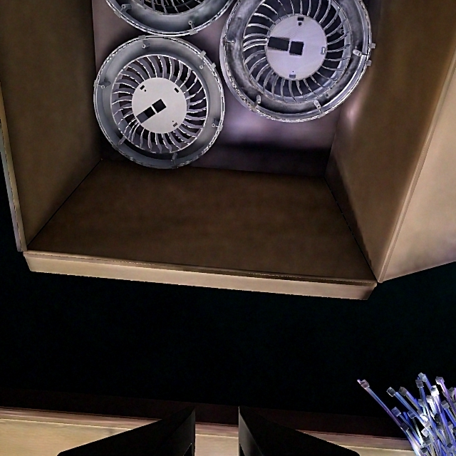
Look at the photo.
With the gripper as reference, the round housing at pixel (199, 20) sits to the left.
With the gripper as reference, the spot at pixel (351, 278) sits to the right.
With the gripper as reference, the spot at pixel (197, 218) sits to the left.
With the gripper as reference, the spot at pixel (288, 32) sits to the right.
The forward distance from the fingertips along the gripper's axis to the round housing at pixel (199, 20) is 0.369 metres.
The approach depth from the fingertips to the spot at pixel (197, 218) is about 0.335 metres.
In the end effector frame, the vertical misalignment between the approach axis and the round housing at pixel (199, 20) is 0.254 metres up.
